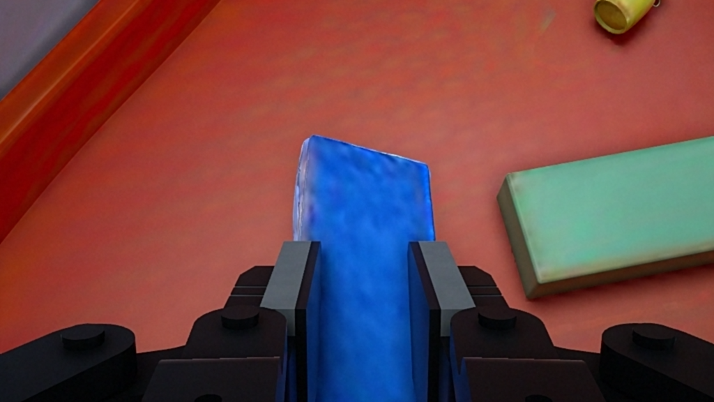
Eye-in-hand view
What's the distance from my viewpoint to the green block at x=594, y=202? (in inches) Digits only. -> 7.3
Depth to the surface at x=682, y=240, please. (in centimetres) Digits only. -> 18.1
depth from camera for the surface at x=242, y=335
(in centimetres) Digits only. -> 9.5
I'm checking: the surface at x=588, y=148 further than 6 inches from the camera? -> Yes
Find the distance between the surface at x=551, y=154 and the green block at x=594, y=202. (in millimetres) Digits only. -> 25
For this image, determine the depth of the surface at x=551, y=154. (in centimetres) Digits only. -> 20.6
